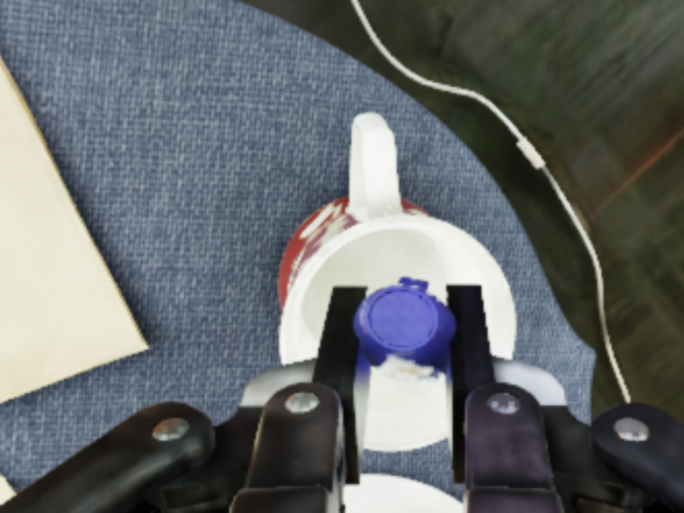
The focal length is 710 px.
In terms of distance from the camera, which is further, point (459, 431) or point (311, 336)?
point (311, 336)

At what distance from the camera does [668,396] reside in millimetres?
1181

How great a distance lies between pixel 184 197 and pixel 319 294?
0.08 meters

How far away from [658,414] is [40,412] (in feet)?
1.06

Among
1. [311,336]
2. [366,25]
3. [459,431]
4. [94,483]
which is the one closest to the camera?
[94,483]

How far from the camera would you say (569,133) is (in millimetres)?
1079

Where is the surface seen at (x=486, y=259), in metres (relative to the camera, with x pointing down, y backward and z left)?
(0.001, -0.270, -0.057)

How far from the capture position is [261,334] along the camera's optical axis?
36.3cm

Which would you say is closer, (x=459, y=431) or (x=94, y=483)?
(x=94, y=483)

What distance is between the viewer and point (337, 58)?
0.34 metres

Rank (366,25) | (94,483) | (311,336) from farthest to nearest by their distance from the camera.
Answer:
(366,25) > (311,336) > (94,483)

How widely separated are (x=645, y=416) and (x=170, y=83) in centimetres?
28.4

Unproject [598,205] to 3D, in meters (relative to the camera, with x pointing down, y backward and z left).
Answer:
(-0.082, -1.106, -0.417)

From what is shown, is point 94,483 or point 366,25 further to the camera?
point 366,25

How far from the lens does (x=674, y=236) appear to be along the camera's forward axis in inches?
44.40

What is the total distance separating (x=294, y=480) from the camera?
9.8 centimetres

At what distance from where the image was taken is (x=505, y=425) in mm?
105

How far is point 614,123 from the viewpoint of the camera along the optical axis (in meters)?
1.08

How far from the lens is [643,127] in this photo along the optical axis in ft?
3.57

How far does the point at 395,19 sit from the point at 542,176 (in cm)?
33.3

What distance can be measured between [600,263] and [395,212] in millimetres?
942

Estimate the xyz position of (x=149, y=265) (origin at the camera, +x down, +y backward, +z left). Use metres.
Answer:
(0.004, -0.352, 0.091)

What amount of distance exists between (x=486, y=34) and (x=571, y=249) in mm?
368
